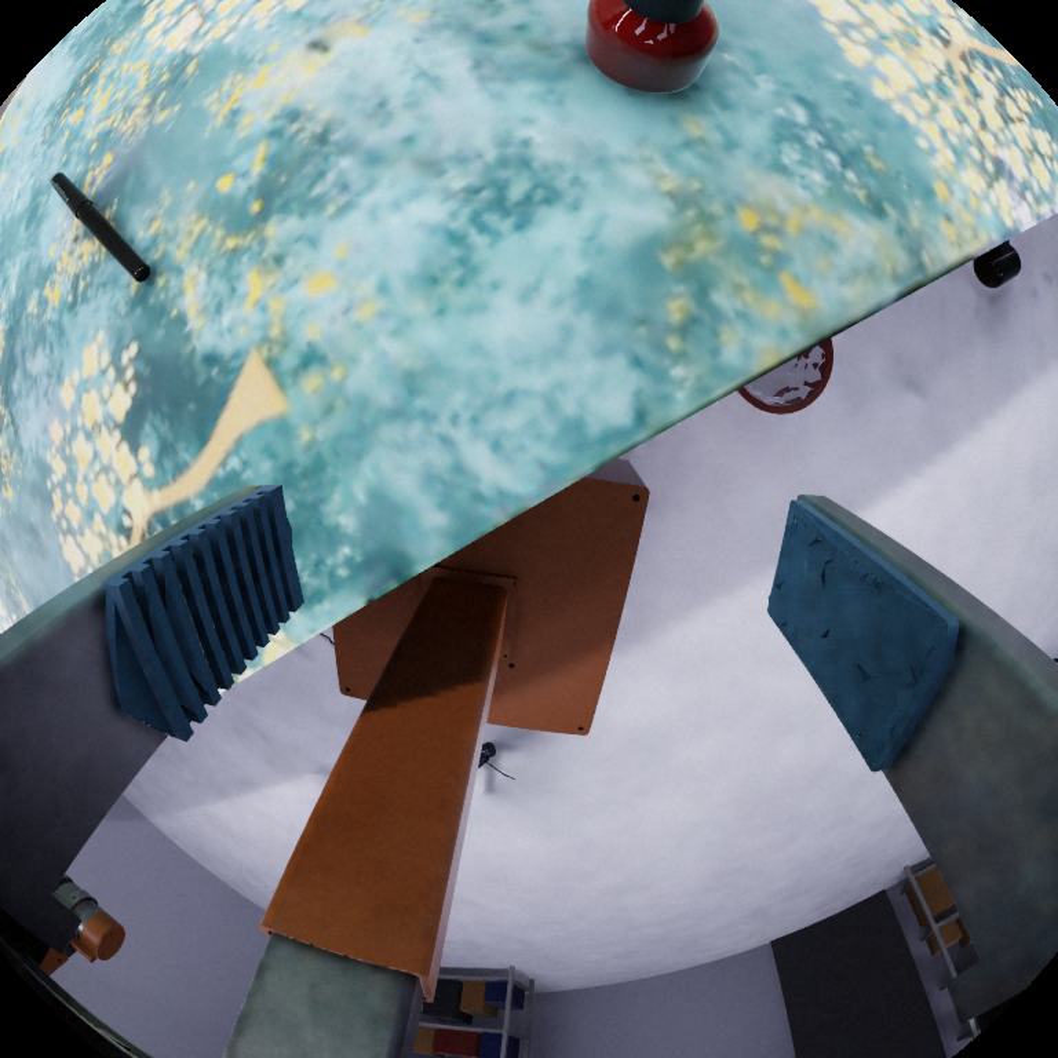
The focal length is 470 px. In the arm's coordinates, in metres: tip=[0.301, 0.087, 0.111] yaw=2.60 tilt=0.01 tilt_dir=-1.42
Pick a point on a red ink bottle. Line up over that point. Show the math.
Red ink bottle: at (613, 24)
Going straight down, the gripper lands at: (543, 446)
Offset right in the image ≈ 0.022 m
Offset up in the image ≈ 0.151 m
Image right, in the arm's axes = (cos(yaw), sin(yaw)) = (cos(2.60), sin(2.60)) = (-0.857, 0.516)
Image up, in the arm's axes = (-sin(yaw), cos(yaw)) = (-0.516, -0.857)
Move = offset right · image right + offset up · image up = 0.022 · (-0.857, 0.516) + 0.151 · (-0.516, -0.857) = (-0.097, -0.118) m
Goal = tip + move = (0.301, 0.087) + (-0.097, -0.118) = (0.204, -0.031) m
Length of the move = √((-0.097)² + (-0.118)²) = 0.153 m
Lined up already (within 0.02 m)? 0.153 ≥ 0.02, so no
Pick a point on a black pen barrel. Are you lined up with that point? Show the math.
Black pen barrel: at (134, 269)
Going straight down, the gripper lands at: (543, 446)
Offset right in the image ≈ -0.187 m
Offset up in the image ≈ 0.094 m
Image right, in the arm's axes = (cos(yaw), sin(yaw)) = (cos(2.60), sin(2.60)) = (-0.857, 0.516)
Image up, in the arm's axes = (-sin(yaw), cos(yaw)) = (-0.516, -0.857)
Move = offset right · image right + offset up · image up = -0.187 · (-0.857, 0.516) + 0.094 · (-0.516, -0.857) = (0.112, -0.177) m
Goal = tip + move = (0.301, 0.087) + (0.112, -0.177) = (0.413, -0.090) m
Length of the move = √(0.112² + (-0.177)²) = 0.209 m
Lined up (within 0.02 m)? 0.209 ≥ 0.02, so no
